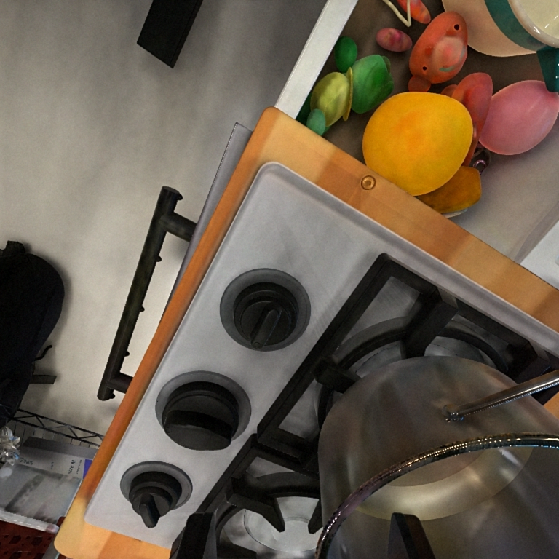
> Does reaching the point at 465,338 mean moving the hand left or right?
Right.
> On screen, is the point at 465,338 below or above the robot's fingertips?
Above.
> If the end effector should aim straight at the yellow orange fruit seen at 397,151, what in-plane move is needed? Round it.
6 cm to the right and 12 cm up.
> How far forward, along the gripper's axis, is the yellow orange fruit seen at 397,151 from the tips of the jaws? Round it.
About 12 cm.
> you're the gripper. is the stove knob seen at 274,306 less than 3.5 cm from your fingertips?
No.
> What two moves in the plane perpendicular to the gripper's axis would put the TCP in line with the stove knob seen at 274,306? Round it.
1 cm to the left and 4 cm up.
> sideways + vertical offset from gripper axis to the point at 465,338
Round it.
9 cm to the right and 2 cm up.
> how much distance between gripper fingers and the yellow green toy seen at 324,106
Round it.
About 20 cm.
